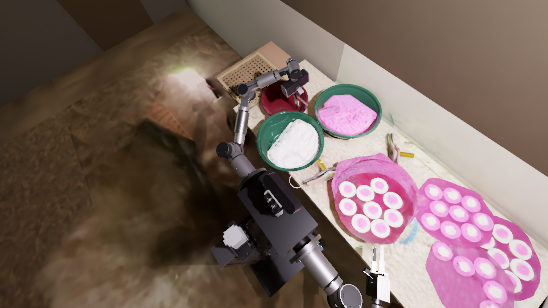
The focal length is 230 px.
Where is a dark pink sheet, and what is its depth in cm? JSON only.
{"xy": [363, 197], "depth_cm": 118.8}
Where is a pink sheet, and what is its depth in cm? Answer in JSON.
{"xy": [444, 212], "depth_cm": 118.1}
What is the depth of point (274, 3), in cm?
173.2
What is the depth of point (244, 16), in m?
2.28
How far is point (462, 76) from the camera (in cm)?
94.6
